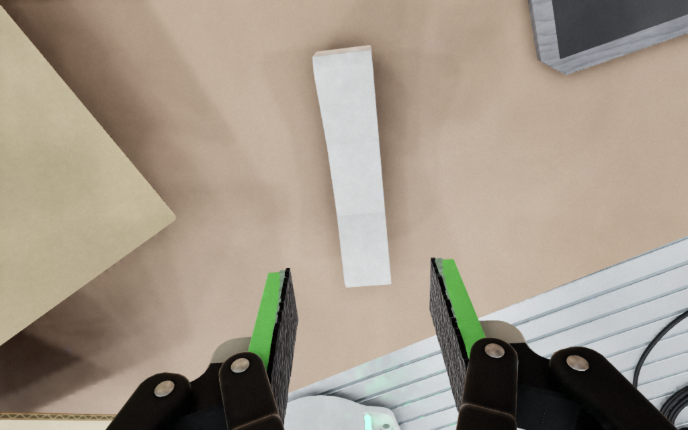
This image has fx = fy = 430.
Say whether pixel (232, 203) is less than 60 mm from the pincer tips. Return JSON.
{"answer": false}

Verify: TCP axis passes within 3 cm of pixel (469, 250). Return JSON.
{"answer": false}

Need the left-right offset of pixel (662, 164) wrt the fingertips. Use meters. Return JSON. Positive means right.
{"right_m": 0.157}

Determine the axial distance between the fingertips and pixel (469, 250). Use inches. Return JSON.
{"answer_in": 3.1}

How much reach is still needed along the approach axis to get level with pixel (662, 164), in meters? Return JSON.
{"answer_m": 0.076}

